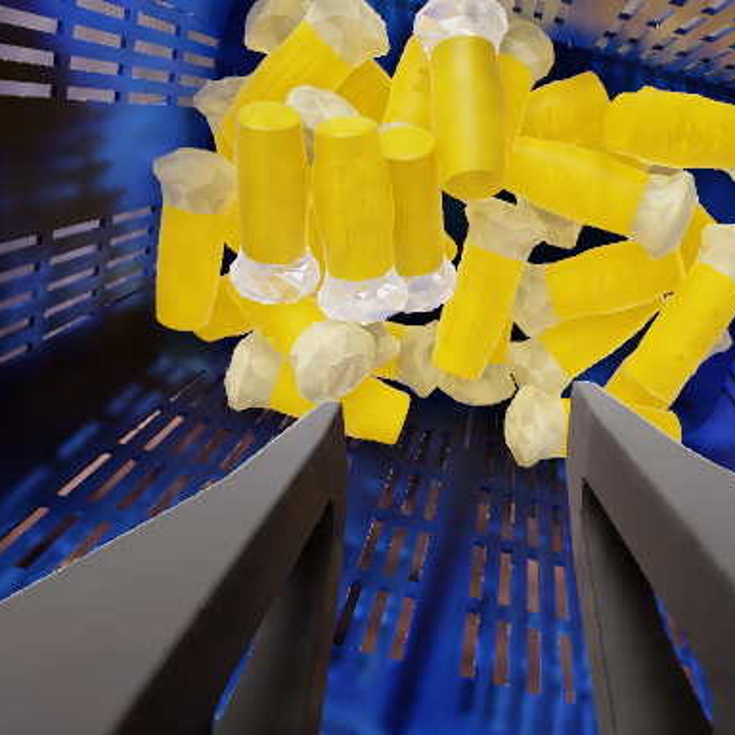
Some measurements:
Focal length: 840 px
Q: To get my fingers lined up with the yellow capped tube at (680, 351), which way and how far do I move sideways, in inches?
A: Right: 2.6 inches.
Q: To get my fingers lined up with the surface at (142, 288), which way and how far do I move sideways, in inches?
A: Left: 3.9 inches.
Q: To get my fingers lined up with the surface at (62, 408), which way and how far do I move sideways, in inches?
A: Left: 4.3 inches.
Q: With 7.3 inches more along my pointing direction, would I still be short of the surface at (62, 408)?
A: No.
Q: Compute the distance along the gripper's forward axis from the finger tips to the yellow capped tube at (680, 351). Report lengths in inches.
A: Approx. 4.5 inches.
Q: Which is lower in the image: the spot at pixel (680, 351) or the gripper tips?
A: The gripper tips.
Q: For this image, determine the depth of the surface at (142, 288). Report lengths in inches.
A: Approx. 10.7 inches.
